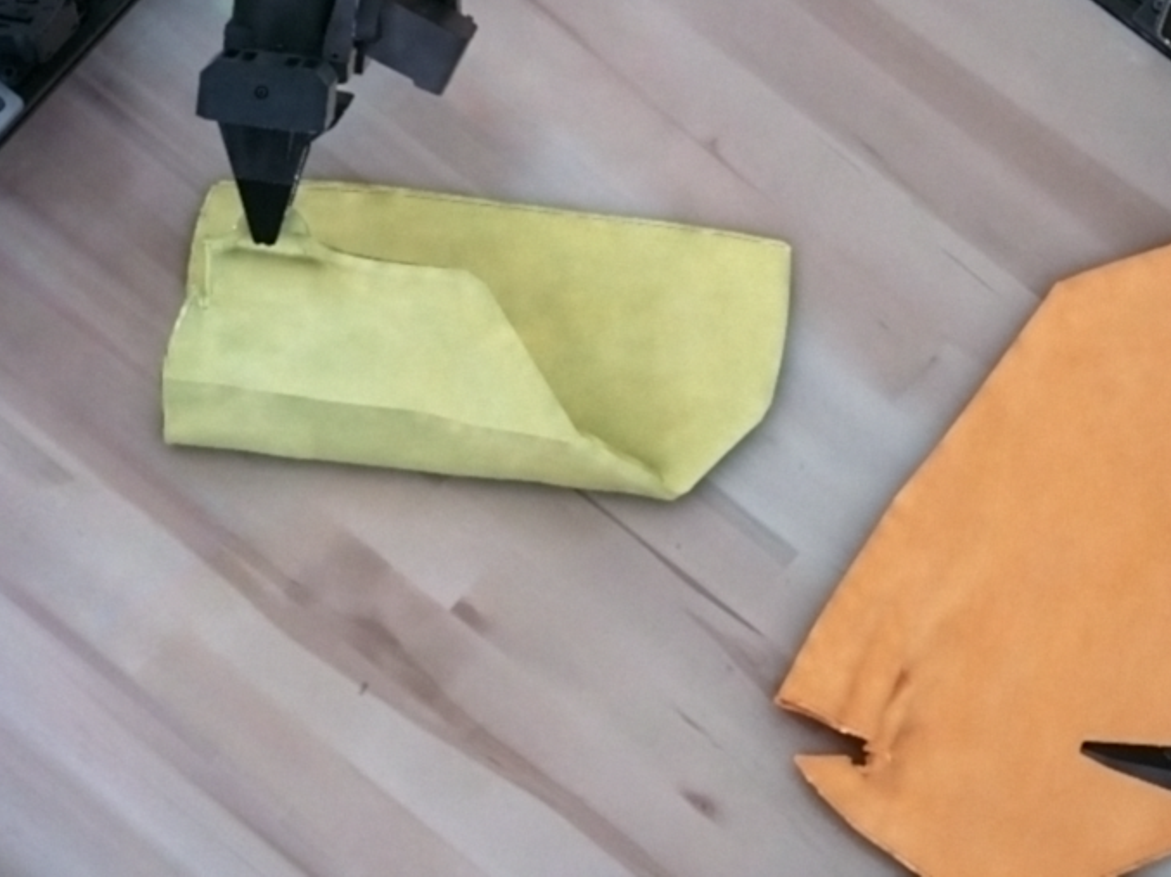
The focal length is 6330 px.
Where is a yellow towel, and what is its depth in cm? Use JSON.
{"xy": [393, 284], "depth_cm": 295.3}
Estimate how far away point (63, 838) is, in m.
2.98
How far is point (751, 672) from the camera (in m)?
3.02
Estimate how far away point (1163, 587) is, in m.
3.02
